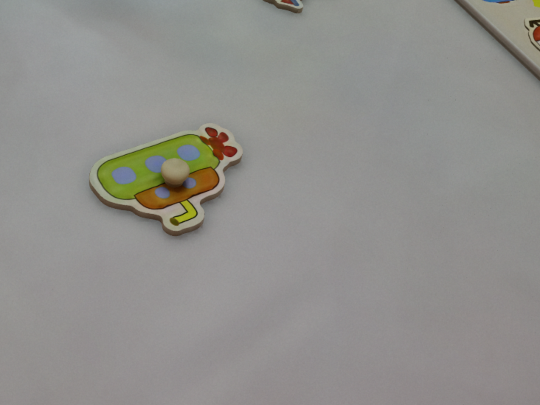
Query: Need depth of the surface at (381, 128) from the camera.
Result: 36.8 cm.
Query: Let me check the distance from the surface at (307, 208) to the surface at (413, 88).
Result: 12.0 cm.
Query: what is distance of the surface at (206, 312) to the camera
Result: 27.5 cm.
